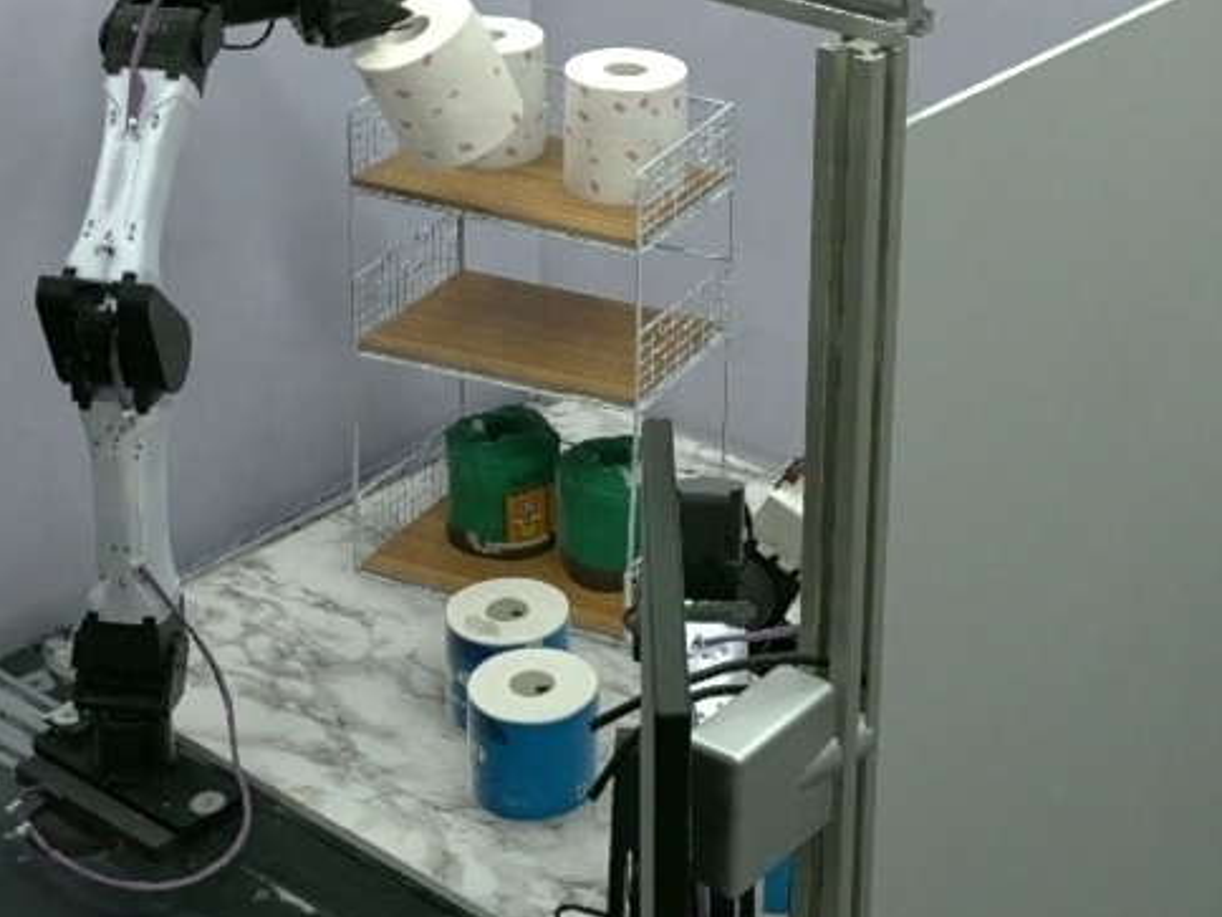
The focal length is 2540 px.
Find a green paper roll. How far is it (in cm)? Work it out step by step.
Location: (526, 453)
Endpoints: (502, 404), (502, 560)
Span in pixels = 560 − 404 = 156 px
Physical span ≈ 15.6 cm
Depth = focal length × physical span ÷ span in pixels = 2540 × 15.6 ÷ 156 = 254.0 cm
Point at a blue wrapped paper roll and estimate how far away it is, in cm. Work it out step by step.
Location: (551, 716)
Endpoints: (533, 649), (533, 820)
Span in pixels = 820 − 649 = 171 px
Physical span ≈ 14.5 cm
Depth = focal length × physical span ÷ span in pixels = 2540 × 14.5 ÷ 171 = 215.4 cm
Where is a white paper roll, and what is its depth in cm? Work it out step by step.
Location: (420, 99)
Endpoints: (404, 20), (483, 156)
Span in pixels = √((483 − 404)² + (156 − 20)²) = 157 px
Physical span ≈ 13.7 cm
Depth = focal length × physical span ÷ span in pixels = 2540 × 13.7 ÷ 157 = 221.6 cm
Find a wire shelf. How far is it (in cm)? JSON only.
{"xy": [493, 329], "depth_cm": 242.6}
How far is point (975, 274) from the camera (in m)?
1.203
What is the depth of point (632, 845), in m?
1.538
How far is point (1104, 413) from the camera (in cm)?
136.1
